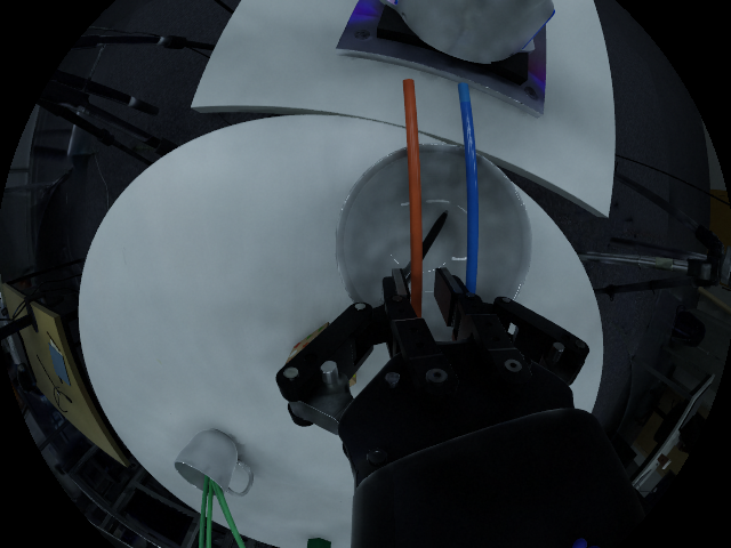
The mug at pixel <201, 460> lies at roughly 242 millimetres from the camera.
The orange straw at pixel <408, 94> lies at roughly 141 millimetres from the camera.
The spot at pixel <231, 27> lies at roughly 191 millimetres from the camera.
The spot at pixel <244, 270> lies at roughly 263 millimetres from the camera.
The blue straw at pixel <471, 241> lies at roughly 164 millimetres from the camera.
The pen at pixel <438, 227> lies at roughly 220 millimetres from the camera.
